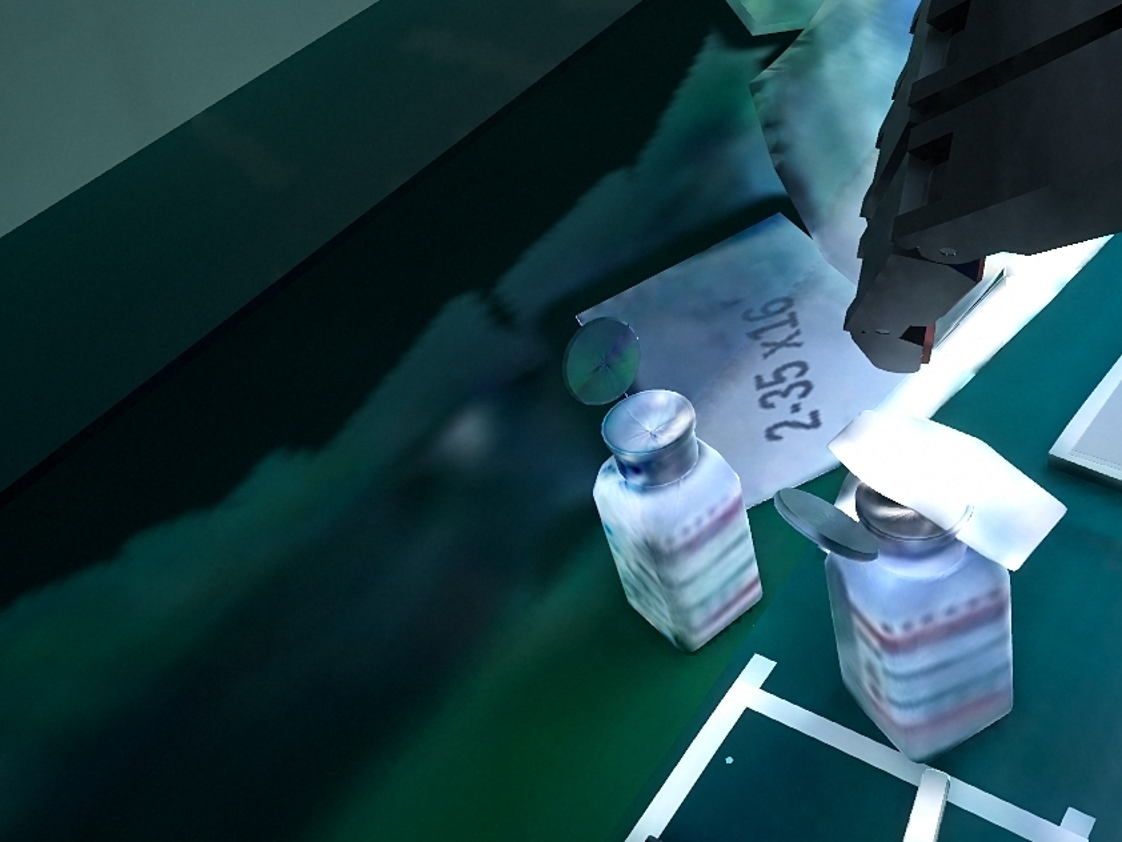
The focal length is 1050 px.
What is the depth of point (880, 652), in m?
0.380
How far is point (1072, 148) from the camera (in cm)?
19.2
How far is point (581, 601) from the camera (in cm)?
52.4
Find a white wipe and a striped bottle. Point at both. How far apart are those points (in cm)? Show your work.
White wipe: pixel (913, 476), depth ≈ 35.0 cm
Striped bottle: pixel (890, 588), depth ≈ 35.9 cm
Gap across the image ≈ 3.9 cm
Depth gap = 35.9 − 35.0 = 0.9 cm
Straight-line distance = √(gap across the image² + depth gap²) = √(3.9² + 0.9²) = 4.0 cm
